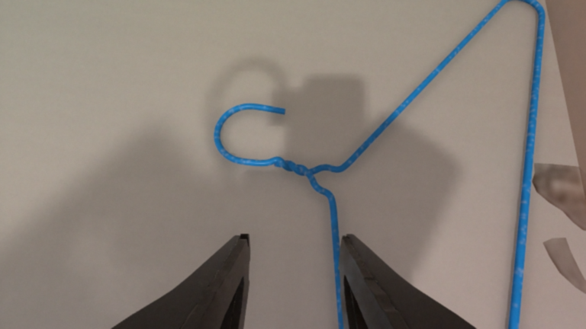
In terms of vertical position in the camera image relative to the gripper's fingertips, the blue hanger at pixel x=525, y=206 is further up.
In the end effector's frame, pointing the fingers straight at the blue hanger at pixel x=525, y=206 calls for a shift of 13.6 cm to the right and 2.4 cm down.
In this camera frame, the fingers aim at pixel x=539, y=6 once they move up.
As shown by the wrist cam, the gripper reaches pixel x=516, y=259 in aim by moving down.
